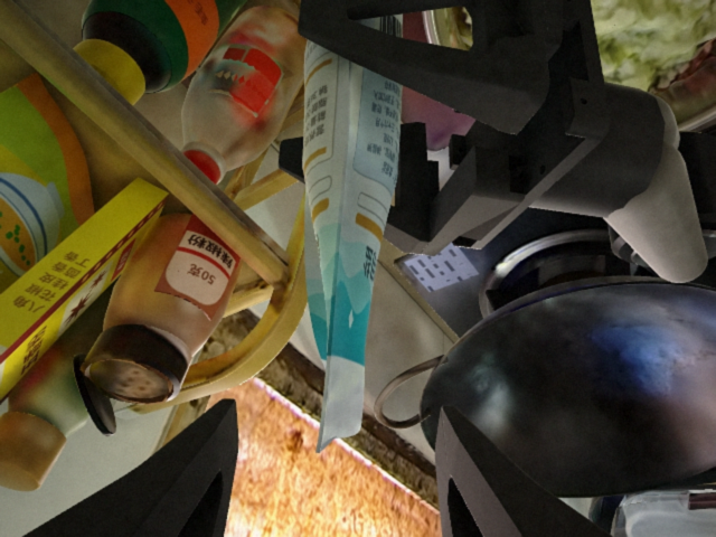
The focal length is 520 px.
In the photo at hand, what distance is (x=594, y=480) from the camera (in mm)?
619

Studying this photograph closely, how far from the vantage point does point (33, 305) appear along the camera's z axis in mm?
232

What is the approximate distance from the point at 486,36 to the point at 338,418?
12.8 cm

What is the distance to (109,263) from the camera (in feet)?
0.917

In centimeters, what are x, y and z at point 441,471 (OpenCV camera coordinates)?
(1.7, 4.2, 10.9)

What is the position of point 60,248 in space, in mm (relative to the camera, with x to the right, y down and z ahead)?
(-144, -9, 252)

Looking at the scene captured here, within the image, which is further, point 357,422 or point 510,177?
point 510,177

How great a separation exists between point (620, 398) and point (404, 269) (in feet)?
0.966

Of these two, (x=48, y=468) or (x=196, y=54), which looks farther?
(x=196, y=54)

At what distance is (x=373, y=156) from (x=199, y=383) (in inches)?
7.50

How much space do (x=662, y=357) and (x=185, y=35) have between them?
0.559 metres

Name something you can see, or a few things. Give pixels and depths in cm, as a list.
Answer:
- red pepper shaker (180, 263): 28.0 cm
- clear bottle (260, 63): 43.3 cm
- yellow seasoning box (64, 300): 24.8 cm

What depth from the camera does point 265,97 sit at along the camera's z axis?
426mm

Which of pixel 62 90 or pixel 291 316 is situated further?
pixel 291 316

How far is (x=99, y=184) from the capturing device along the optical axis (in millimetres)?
304

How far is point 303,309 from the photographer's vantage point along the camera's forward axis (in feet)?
1.023

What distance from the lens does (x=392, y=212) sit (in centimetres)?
24.6

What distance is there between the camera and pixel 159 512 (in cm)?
7.0
